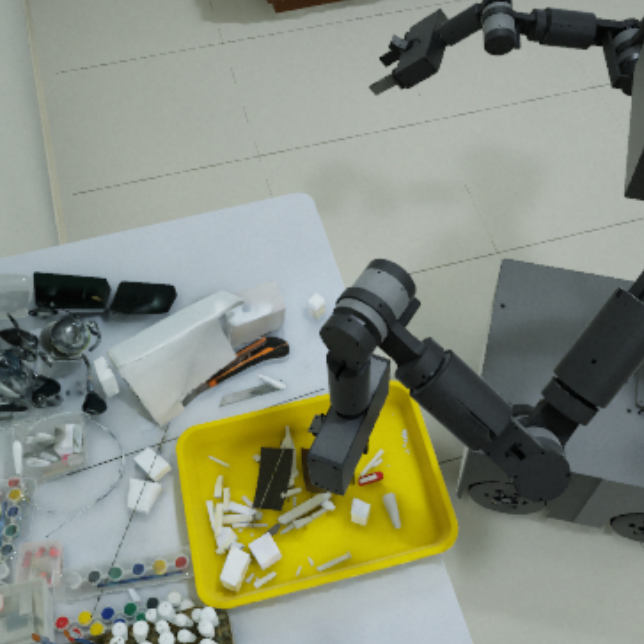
Find the distance between the clear container located at (x=31, y=463) and the paint pot strip located at (x=157, y=568). (in centimetres) A rough figure will do.
Answer: 24 cm
farther from camera: the foam block located at (x=242, y=329) than the paint pot strip located at (x=157, y=568)? Write 1 for yes and 0 for no.
Answer: 1
how far away is the yellow plastic tray located at (x=396, y=435) from the camera in this shot
(in centimetres) A rough figure will do.
Answer: 112 cm
Estimate the distance from the camera to the clear container located at (x=31, y=463). (in centimetres) A rough figure will do.
Answer: 109 cm
Who's farther from the camera here, the spot at pixel (x=596, y=511) or the spot at pixel (x=565, y=476)?
Answer: the spot at pixel (x=596, y=511)
Which is the far one, the spot at pixel (x=334, y=517) or the spot at pixel (x=563, y=327)?
Answer: the spot at pixel (x=563, y=327)
Calculate the distance from the foam block located at (x=242, y=329) to the spot at pixel (x=334, y=517). (in centimetres) A rough figure will do.
Answer: 33 cm
Estimate the camera's range to the spot at pixel (x=270, y=426). (in centimetres) A rough figure will do.
Answer: 113 cm
